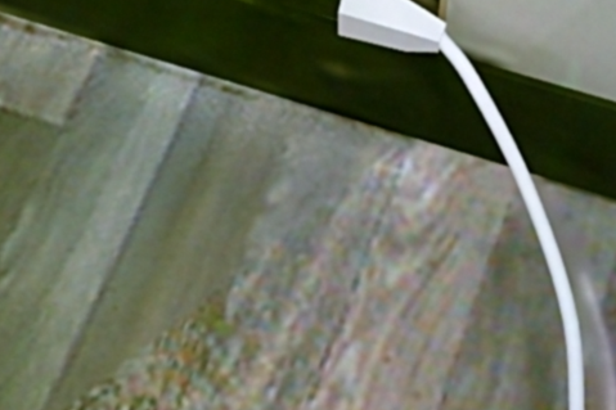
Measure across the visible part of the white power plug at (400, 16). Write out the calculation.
Real size ≈ 5.6 cm
Opposite edges: (340, 1), (444, 27)
Apparent size = sqrt((444 - 340)^2 + (27 - 1)^2) = 107 px
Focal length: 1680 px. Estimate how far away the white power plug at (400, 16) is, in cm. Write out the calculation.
Depth = focal length * real size / apparent size = 1680 * 5.6 / 107 = 87.9 cm
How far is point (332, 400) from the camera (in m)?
0.923
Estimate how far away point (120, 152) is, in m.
1.010
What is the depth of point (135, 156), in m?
1.008
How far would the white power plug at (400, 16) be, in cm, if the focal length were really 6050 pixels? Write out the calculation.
Depth = focal length * real size / apparent size = 6050 * 5.6 / 107 = 316.6 cm
